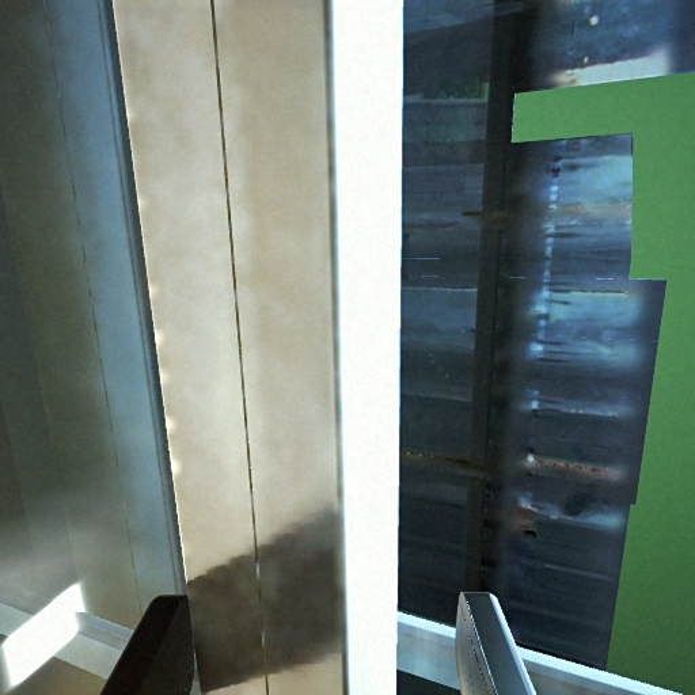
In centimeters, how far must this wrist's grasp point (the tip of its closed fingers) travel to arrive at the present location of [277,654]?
2.0

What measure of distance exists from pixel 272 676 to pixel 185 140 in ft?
0.29

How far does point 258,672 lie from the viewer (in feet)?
0.27

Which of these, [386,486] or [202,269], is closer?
[202,269]

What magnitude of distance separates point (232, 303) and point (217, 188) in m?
0.02

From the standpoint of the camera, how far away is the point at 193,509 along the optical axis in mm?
77

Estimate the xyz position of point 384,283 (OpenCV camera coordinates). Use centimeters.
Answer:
(0.6, -1.1, 7.7)

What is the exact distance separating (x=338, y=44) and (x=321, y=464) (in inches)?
2.15

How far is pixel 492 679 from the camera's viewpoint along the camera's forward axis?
71mm

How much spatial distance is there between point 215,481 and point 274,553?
0.01 metres

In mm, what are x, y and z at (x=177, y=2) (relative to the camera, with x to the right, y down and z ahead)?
(-22, -44, 57)

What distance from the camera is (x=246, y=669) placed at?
0.08 metres

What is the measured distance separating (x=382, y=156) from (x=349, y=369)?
3.5cm

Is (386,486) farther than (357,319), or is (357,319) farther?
(386,486)

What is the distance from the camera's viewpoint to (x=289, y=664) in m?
0.08

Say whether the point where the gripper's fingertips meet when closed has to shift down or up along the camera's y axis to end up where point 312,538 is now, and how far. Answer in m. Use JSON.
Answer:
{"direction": "up", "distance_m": 0.029}

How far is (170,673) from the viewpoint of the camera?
0.08 m

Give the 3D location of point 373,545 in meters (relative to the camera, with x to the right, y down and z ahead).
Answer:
(0.005, 0.036, 0.083)

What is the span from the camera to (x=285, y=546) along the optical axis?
72 mm

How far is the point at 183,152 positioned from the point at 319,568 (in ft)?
0.21

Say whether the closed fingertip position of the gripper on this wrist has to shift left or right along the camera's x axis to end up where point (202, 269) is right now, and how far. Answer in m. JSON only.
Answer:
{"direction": "left", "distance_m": 0.017}

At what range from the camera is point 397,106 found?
0.08 metres

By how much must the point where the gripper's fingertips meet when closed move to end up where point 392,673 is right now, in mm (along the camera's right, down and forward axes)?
(15, 19, 10)

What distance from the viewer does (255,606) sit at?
0.08 m
